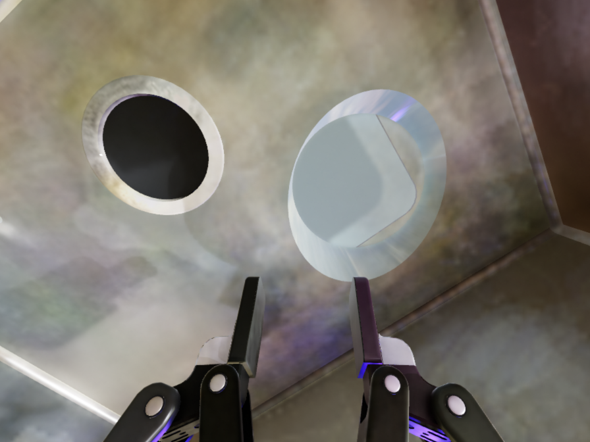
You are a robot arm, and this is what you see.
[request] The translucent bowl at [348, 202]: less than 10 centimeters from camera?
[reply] no
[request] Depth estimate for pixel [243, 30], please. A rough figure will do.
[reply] It's 18 centimeters away.
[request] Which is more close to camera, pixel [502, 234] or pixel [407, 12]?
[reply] Looks like pixel [407, 12].
